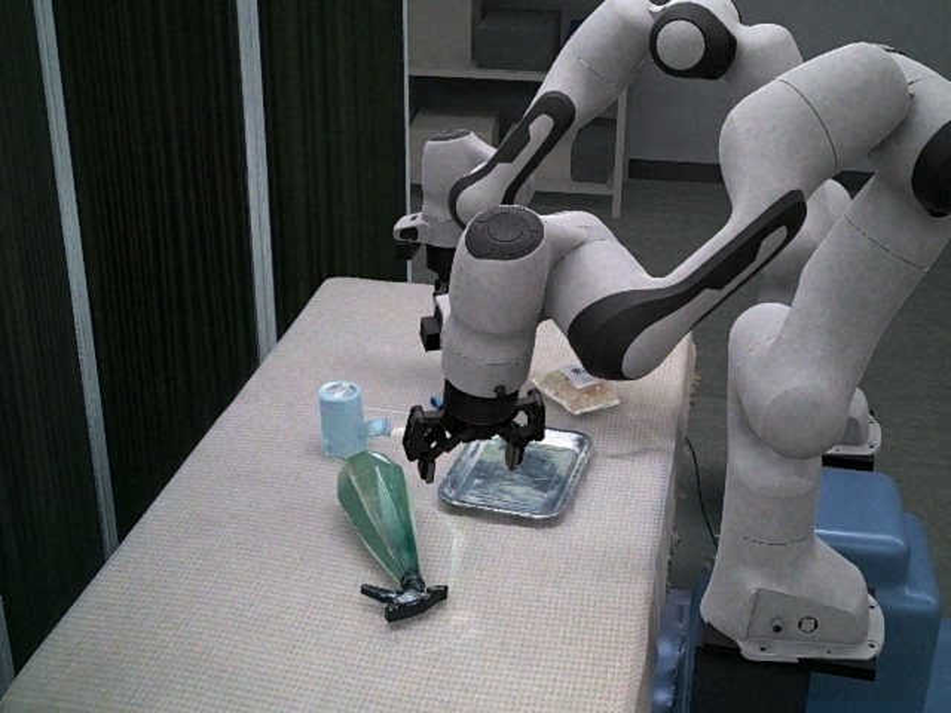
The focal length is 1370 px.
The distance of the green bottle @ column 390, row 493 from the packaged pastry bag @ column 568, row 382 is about 0.5 meters.
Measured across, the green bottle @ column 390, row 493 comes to 0.1 meters.
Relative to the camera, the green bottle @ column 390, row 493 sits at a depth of 1.9 meters.
